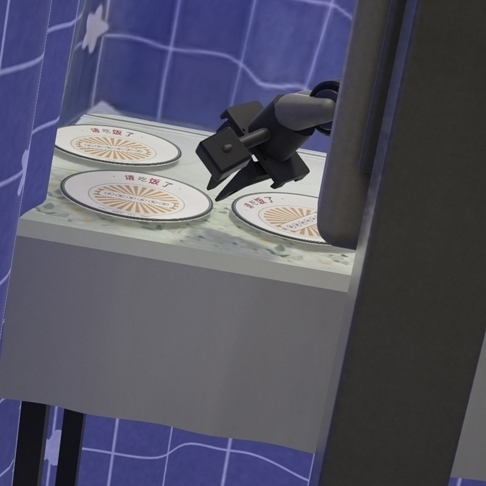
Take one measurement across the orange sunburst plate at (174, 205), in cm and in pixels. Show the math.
True size ≈ 18.0 cm
Edges: (59, 185), (213, 207)
Size in pixels = √((213 − 59)² + (207 − 185)²) = 156 px
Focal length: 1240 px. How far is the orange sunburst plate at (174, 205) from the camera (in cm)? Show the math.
Depth = focal length × true size ÷ size in pixels = 1240 × 18.0 ÷ 156 = 143.1 cm
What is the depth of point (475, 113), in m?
0.889
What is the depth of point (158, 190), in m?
1.508
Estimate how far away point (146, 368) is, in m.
1.400
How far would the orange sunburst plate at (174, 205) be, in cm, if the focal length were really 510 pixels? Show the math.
Depth = focal length × true size ÷ size in pixels = 510 × 18.0 ÷ 156 = 58.8 cm
